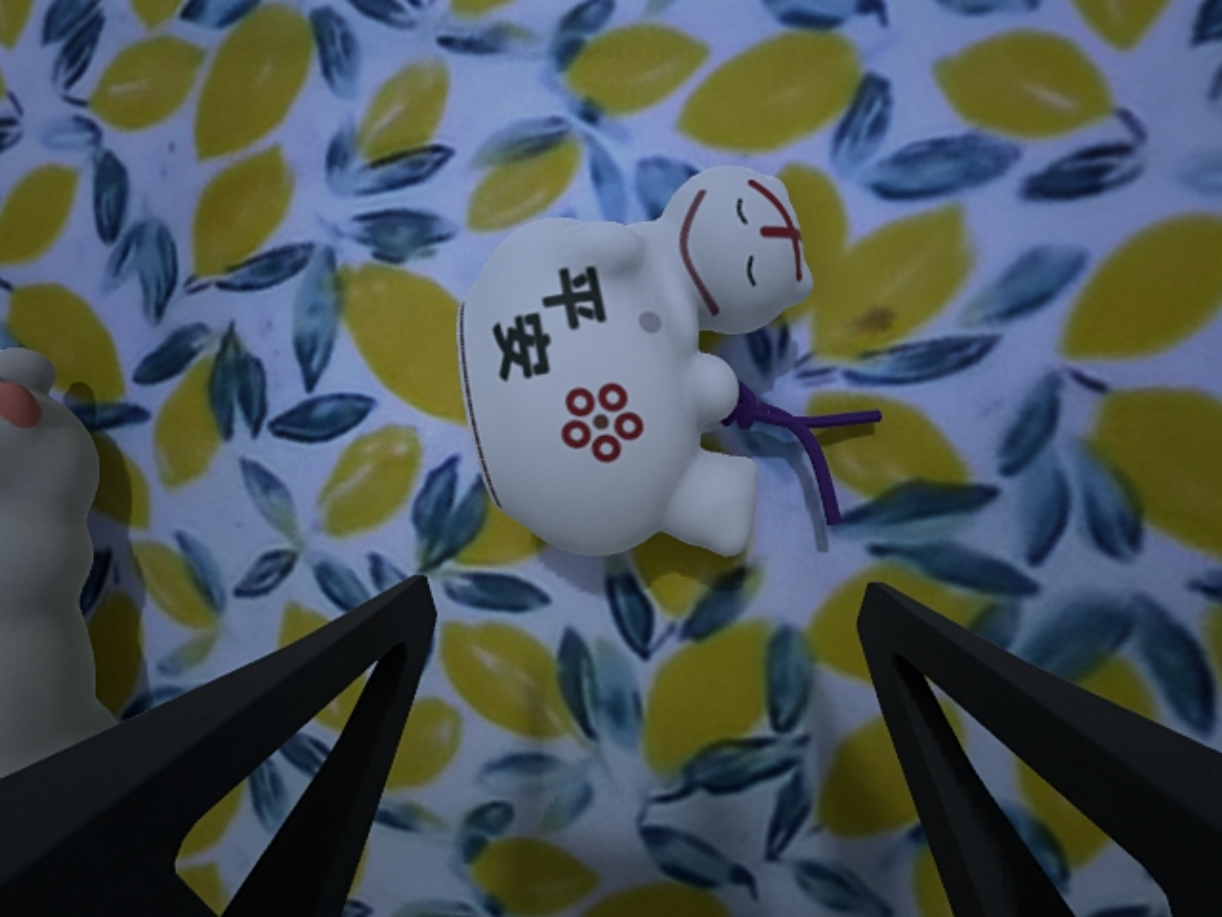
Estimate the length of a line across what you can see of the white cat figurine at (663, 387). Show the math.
True size ≈ 9.9 cm
Edges: (614, 221), (713, 551)
Size in the image = √((713 − 614)² + (551 − 221)²) = 345 px
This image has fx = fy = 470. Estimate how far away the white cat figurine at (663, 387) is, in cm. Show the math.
Distance from the camera = focal length × true size ÷ size in the image = 470 × 9.9 ÷ 345 = 13.5 cm
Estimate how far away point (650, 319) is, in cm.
13.3
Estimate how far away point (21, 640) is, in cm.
17.8
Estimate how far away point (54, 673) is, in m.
0.183
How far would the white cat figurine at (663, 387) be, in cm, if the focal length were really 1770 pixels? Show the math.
Distance from the camera = focal length × true size ÷ size in the image = 1770 × 9.9 ÷ 345 = 50.8 cm
